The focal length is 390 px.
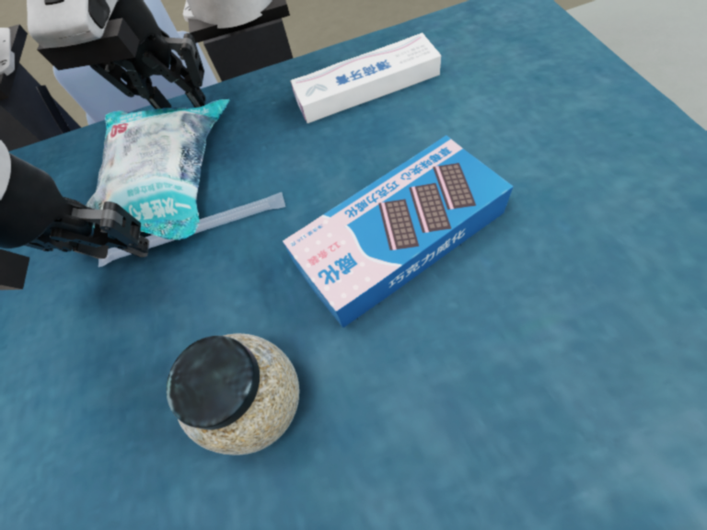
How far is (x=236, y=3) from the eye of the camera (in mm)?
624

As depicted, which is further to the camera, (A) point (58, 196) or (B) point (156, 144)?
(B) point (156, 144)

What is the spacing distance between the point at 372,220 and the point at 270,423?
0.671 ft

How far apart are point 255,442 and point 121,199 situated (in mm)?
336

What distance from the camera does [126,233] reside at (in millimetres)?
376

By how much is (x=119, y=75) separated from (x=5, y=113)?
0.34 metres

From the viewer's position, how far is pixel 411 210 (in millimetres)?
383

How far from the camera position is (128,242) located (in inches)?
15.42

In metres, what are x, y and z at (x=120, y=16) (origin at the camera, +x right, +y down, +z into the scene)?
(-0.247, -0.263, 0.409)

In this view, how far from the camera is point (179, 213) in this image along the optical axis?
1.498ft

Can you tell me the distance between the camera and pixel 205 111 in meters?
0.54

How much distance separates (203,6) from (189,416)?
25.79 inches

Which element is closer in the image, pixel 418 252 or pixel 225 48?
pixel 418 252

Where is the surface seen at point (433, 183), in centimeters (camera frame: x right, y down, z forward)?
(8.1, -8.3, 39.4)

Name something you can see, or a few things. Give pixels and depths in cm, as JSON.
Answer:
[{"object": "cookie box", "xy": [358, 247], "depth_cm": 37.0}, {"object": "white toothpaste box", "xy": [412, 58], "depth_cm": 51.7}]

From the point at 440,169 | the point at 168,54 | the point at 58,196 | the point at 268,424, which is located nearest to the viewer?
the point at 268,424

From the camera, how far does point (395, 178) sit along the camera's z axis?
404mm

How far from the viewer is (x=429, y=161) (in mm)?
410
